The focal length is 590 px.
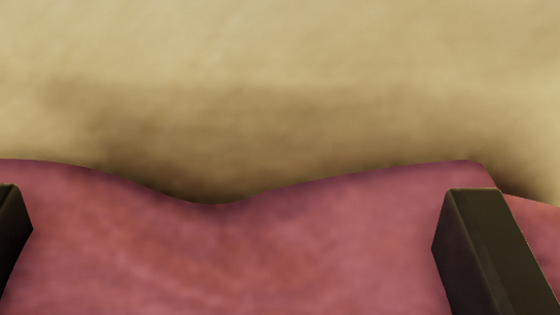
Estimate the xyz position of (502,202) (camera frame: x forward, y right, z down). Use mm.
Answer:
(78, 29, 6)

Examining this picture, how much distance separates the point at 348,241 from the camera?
0.093m

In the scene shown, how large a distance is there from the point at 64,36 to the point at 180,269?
1.45 inches

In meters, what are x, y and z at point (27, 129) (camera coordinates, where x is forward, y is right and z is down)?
(0.096, -0.042, -0.005)

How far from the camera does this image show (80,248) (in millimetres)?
82

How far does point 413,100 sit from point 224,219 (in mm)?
38

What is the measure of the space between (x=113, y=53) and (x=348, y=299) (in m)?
0.049

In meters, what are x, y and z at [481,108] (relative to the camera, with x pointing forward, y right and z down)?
(0.096, 0.032, -0.008)

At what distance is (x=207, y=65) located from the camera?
8.8 centimetres

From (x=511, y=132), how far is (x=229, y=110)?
0.155ft

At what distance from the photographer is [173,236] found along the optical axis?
9.1 centimetres

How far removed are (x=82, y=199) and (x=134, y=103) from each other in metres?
0.017

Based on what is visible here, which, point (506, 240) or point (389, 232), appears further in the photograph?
point (389, 232)

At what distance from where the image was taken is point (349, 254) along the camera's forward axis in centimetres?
9.1

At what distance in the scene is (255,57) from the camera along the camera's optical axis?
0.087m

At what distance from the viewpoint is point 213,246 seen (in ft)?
0.304

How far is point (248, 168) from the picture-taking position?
105 mm

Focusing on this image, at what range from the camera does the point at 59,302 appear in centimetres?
7.4

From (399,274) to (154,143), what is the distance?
45 millimetres
